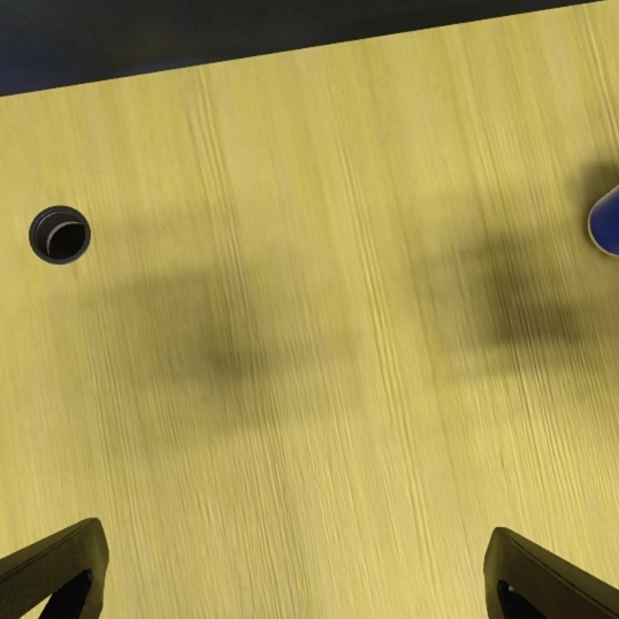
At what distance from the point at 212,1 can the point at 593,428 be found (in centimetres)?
51.7

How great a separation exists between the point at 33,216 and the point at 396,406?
1.311ft

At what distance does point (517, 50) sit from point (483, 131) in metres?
0.10

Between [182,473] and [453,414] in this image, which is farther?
[453,414]

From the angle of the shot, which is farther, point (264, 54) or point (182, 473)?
point (264, 54)

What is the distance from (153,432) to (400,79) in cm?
43.5

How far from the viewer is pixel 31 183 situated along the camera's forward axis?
42.3 centimetres

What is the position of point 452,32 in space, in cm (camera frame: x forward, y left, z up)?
(50.7, -14.4, 25.5)

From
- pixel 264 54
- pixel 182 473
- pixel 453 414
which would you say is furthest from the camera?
pixel 264 54

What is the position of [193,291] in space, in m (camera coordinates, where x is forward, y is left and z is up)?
(0.393, 0.115, 0.001)

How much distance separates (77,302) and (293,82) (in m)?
0.31

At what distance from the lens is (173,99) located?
0.46 meters

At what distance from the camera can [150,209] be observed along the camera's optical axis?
42.0 centimetres

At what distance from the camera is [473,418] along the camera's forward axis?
1.189 ft

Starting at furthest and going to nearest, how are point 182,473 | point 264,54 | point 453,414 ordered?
1. point 264,54
2. point 453,414
3. point 182,473

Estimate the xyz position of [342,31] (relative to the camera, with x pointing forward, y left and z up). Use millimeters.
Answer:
(498, -30, 253)

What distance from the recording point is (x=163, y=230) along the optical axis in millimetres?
413

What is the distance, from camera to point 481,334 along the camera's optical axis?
393mm

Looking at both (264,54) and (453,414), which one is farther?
(264,54)

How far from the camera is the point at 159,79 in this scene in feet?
1.54

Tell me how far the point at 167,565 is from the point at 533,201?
1.668ft

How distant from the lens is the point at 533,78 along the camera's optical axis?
494 mm

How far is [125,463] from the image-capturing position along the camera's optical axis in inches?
12.95
